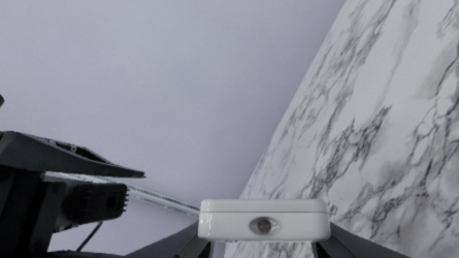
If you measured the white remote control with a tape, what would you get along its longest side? about 5.2 centimetres
